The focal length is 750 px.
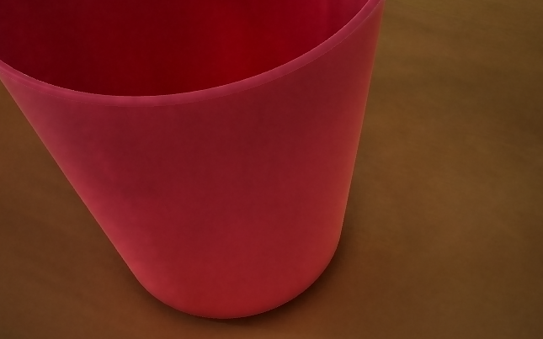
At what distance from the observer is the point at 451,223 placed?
0.187m

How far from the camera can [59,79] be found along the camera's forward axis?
16.2 centimetres

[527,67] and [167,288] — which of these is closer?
[167,288]

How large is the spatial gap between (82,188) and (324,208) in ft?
0.156

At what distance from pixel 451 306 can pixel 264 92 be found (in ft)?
0.289

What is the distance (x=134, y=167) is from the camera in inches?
4.74

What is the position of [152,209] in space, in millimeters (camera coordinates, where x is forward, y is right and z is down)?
(131, -21, 7)

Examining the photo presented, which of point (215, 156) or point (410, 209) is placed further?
point (410, 209)

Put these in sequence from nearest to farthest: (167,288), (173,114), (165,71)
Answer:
(173,114), (167,288), (165,71)

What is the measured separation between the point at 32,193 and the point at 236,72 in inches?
2.57

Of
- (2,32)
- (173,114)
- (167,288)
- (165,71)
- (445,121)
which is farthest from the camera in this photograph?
(445,121)

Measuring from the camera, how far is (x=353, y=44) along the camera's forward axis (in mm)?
116

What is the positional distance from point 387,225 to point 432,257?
0.55 inches

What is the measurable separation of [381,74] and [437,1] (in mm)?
38

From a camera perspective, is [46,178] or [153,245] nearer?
[153,245]

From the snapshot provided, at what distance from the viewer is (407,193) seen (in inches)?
7.63

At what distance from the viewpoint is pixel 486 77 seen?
0.218m

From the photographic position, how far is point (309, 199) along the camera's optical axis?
5.59 inches

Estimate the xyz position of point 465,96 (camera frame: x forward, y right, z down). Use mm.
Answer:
(214, 55, -21)

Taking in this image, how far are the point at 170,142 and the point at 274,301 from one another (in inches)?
2.72

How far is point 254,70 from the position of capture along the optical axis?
0.628 ft

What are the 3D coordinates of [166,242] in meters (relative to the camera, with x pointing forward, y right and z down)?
(0.142, -0.020, 0.014)

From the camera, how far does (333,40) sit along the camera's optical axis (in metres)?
0.109
